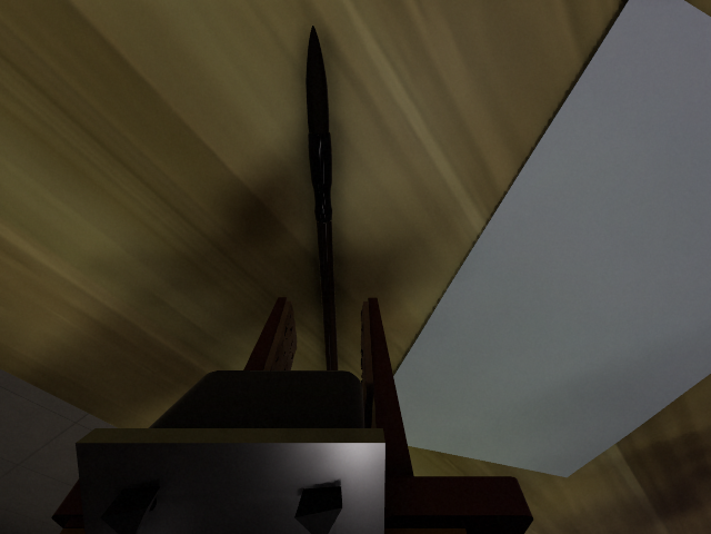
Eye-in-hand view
### Could you figure out which of point [386, 395] and the sumi brush at [313, 92] is farther away? Reply in plain English.
The sumi brush at [313, 92] is deeper.

### Between point [503, 330] and point [88, 399], which is further from where the shot was taken? Reply in plain English.
Point [88, 399] is more distant.

### how far is it the sumi brush at [313, 92] to point [614, 75]
[inches] Reply in plain English.
4.7 in or so.

### Less than 2.8 in from the camera: is that where point [53, 162] is? True or false?
False.

